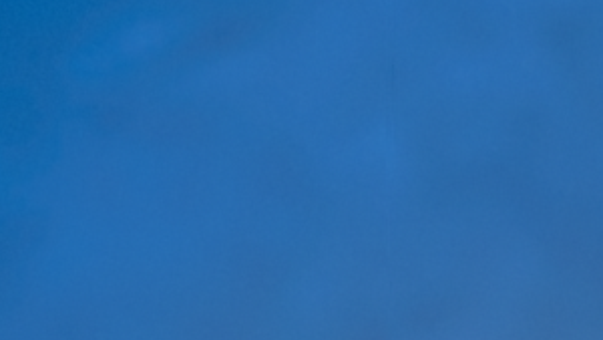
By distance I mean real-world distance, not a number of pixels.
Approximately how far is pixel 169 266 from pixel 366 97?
15 millimetres

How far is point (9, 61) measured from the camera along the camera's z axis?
7.3 centimetres

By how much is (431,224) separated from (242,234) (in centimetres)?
1.1

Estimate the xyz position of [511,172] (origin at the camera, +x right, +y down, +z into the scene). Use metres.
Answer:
(0.012, 0.000, 0.069)

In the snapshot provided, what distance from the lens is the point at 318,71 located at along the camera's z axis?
0.07m

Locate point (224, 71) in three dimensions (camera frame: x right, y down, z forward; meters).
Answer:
(-0.004, -0.006, 0.072)

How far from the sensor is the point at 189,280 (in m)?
0.07

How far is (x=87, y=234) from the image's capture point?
0.230ft

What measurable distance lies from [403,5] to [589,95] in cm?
1.2

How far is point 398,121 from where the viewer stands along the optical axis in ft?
0.23

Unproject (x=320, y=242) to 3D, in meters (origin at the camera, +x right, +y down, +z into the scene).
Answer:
(0.001, 0.004, 0.069)

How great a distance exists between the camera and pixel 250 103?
2.81 inches

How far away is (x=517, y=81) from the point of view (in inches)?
2.77

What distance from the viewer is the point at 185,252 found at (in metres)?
0.07

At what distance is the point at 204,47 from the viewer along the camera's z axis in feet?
0.24
